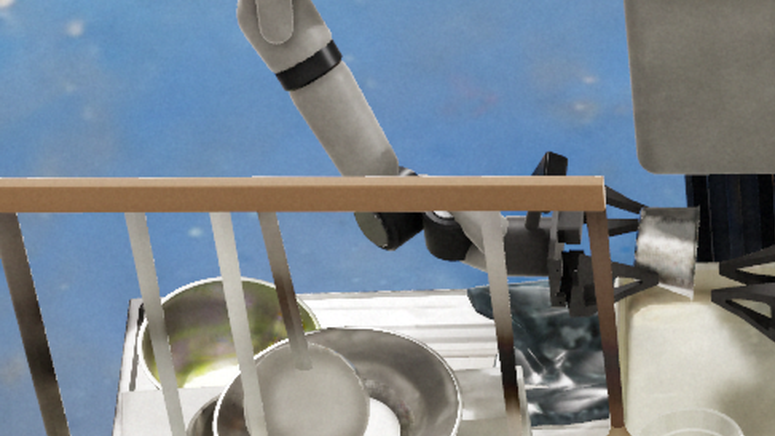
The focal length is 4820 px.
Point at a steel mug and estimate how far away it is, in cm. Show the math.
Pixel: (676, 269)
Edges: (662, 287), (669, 207)
Size in pixels = sqrt((669 - 662)^2 + (287 - 207)^2) = 80 px
Actual size: about 7.5 cm
Distance from the camera = focal length * actual size / size in pixels = 4820 * 7.5 / 80 = 451.9 cm
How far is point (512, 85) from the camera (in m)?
6.15
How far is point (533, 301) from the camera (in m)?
4.81
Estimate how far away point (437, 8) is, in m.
6.25
